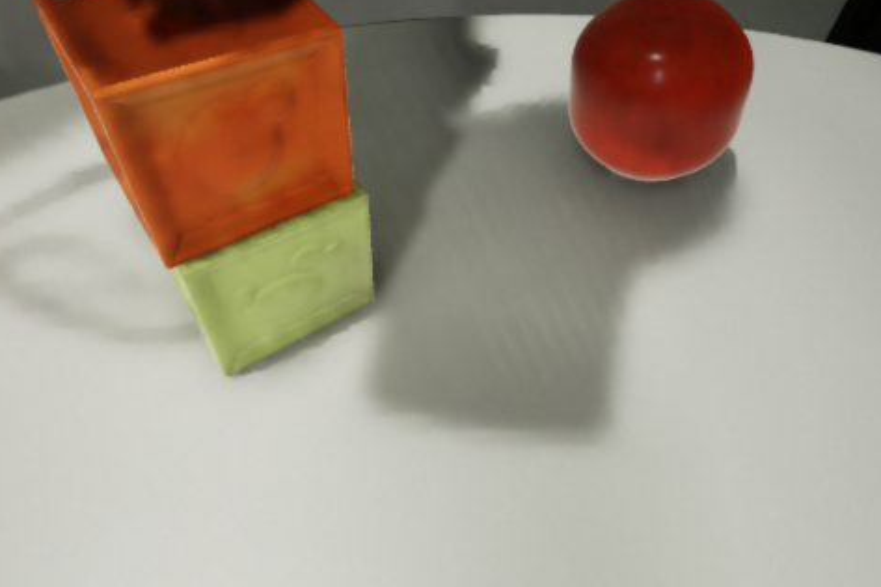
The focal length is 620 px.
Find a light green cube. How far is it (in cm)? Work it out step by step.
Location: (319, 280)
Edges: (195, 324), (370, 236)
Apparent size = √((370 − 195)² + (324 − 236)²) = 196 px
Actual size ≈ 6.5 cm
Depth = focal length × actual size / apparent size = 620 × 6.5 / 196 = 20.6 cm
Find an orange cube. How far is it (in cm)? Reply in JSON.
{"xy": [207, 92], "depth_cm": 13.5}
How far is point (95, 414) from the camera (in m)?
0.182
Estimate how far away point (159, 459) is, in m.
0.175
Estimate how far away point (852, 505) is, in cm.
18.6
